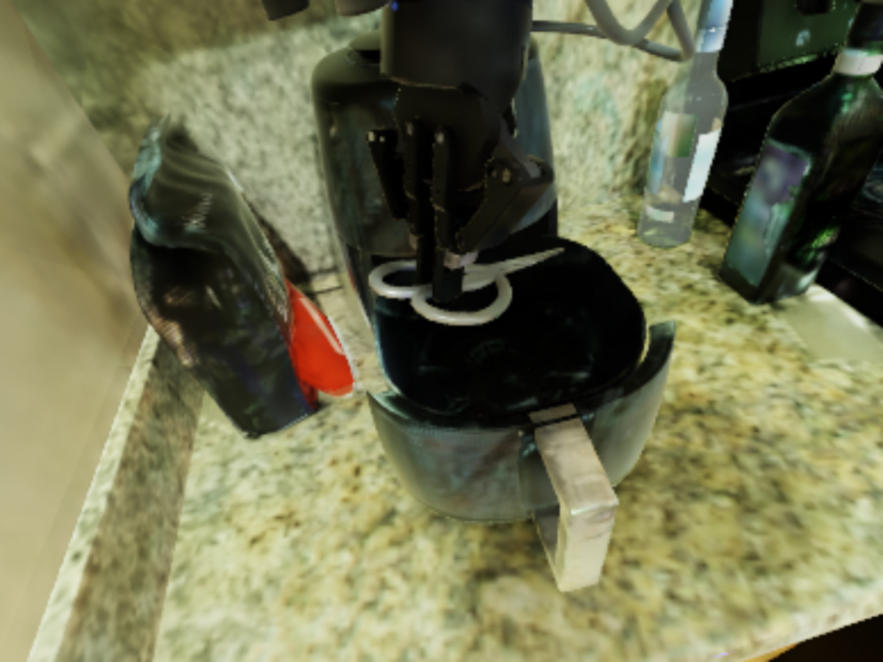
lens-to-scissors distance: 26.9 centimeters
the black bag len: 32.9 centimeters
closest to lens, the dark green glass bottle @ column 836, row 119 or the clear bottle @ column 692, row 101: the dark green glass bottle
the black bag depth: 47.5 centimeters
